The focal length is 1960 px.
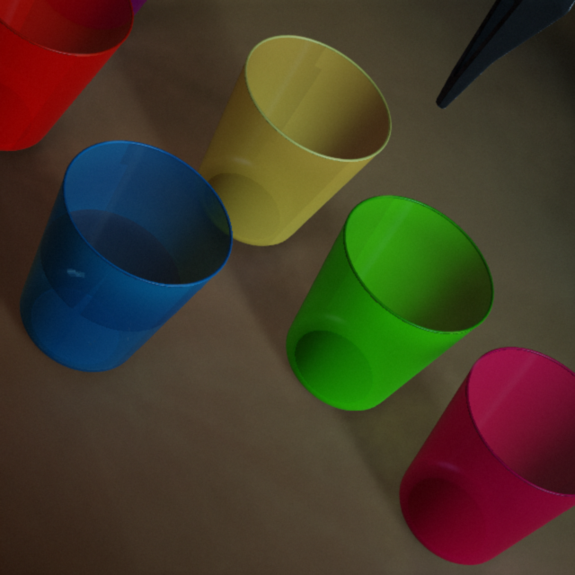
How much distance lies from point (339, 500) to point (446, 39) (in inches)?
14.03

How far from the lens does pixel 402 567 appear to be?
0.880 metres

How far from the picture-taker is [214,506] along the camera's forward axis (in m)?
0.851

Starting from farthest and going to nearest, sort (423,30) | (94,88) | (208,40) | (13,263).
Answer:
(423,30) > (208,40) > (94,88) > (13,263)

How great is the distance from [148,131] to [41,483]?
0.228 m

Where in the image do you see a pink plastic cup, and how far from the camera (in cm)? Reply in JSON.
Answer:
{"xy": [498, 420], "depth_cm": 90.6}

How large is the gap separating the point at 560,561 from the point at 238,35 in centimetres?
33.3

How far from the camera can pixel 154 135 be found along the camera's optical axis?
0.977 metres

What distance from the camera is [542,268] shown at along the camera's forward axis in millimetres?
1053

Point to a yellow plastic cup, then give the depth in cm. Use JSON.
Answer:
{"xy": [315, 112], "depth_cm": 96.5}

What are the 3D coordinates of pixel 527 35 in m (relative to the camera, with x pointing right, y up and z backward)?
(0.107, 0.113, -0.876)

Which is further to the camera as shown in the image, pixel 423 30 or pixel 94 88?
pixel 423 30

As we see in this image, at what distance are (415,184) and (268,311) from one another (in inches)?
5.87

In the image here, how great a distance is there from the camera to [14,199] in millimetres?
907

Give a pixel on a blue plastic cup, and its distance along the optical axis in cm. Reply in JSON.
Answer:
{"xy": [145, 199], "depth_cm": 86.2}

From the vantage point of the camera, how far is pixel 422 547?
893 mm

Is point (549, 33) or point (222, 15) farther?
point (549, 33)

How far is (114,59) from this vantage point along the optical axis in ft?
3.270

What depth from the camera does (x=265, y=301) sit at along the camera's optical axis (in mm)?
942

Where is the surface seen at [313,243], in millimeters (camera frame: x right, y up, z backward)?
(13, 22, -982)

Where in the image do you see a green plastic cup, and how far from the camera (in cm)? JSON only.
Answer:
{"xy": [379, 290], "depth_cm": 93.8}
